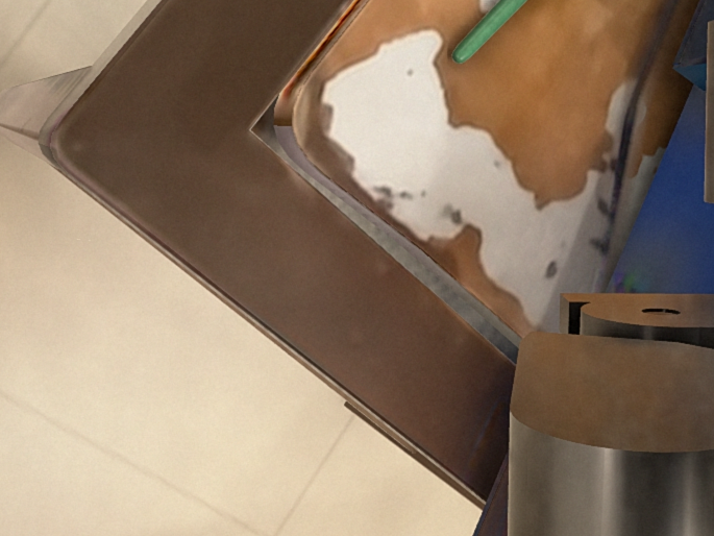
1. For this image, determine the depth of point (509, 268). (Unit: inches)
Roughly 12.9 in
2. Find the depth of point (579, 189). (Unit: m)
Roughly 0.339 m
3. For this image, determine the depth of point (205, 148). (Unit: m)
Roughly 0.284 m
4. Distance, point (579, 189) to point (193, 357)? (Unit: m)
Roughly 0.851 m
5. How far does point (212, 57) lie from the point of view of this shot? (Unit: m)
Roughly 0.280 m
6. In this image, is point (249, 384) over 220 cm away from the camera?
No
